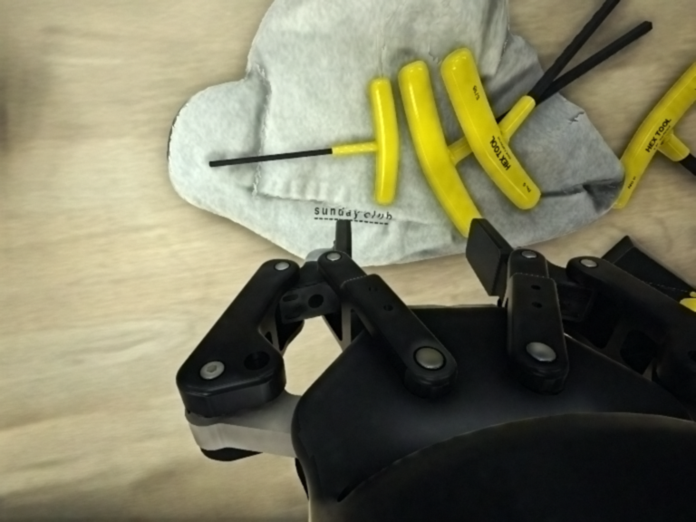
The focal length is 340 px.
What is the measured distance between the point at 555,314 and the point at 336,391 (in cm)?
5.8

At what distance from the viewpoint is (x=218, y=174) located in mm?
219

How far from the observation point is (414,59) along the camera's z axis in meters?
0.22

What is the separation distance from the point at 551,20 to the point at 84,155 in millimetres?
351

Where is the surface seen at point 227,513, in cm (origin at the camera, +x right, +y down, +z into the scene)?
(-12.4, 26.1, 34.6)

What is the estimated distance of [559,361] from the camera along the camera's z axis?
0.07 meters

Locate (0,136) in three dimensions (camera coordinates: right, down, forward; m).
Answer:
(-0.231, -0.083, 0.223)

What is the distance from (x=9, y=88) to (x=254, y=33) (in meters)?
0.16

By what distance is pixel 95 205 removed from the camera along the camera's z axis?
24.3 cm

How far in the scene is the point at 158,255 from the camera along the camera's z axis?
10.23 inches

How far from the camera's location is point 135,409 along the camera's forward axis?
0.972 feet

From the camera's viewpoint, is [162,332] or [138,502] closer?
[162,332]

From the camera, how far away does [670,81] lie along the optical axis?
275 mm

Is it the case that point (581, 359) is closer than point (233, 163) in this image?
Yes

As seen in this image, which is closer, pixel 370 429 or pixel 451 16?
pixel 370 429

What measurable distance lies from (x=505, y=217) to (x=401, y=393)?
233mm

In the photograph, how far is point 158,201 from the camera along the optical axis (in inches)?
9.78

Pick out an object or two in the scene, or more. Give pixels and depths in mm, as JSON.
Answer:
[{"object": "large yellow-handled wrench", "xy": [646, 134], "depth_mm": 271}, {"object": "yellow handled wrench", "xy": [468, 93], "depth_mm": 202}, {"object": "small yellow wrench", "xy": [388, 130], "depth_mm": 213}]
